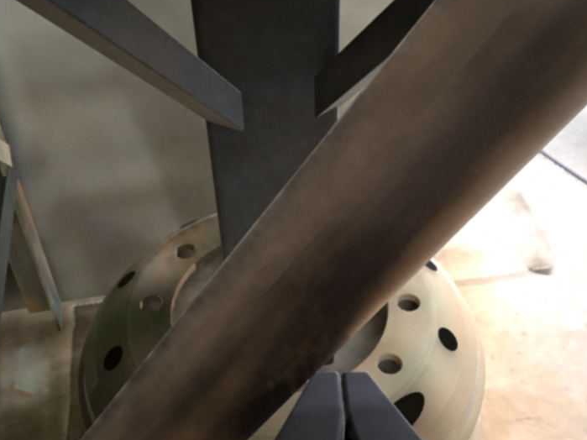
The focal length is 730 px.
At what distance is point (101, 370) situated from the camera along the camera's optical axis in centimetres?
89.3

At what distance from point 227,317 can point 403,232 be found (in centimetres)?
2.0

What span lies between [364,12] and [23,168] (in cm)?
57.1

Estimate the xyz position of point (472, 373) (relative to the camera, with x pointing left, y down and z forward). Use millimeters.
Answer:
(-219, 188, 899)

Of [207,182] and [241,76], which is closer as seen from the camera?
[241,76]

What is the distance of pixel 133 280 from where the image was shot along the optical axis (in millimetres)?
973

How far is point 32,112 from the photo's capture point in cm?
107.7

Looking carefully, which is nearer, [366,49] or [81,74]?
[366,49]

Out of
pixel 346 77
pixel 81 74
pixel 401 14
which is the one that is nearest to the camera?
pixel 401 14

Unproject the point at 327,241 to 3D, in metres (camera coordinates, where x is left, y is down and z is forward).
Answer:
(-0.003, 0.002, 0.062)

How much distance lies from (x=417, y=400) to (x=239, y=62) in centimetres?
43.3

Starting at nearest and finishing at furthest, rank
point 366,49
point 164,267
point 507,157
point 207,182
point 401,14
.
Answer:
point 507,157
point 401,14
point 366,49
point 164,267
point 207,182

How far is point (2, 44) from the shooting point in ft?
3.29

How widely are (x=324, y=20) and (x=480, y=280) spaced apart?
0.84 m

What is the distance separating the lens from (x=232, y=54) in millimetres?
627

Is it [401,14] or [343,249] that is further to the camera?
[401,14]

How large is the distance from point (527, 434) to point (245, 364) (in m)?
1.14

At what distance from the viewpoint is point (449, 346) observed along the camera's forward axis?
0.89 meters

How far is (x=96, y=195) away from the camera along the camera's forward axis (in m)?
1.20

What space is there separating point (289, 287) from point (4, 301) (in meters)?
1.35

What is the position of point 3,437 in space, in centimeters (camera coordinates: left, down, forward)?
(44.2, 33.1, 112.7)

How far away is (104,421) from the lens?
84mm

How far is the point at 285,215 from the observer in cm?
6.5
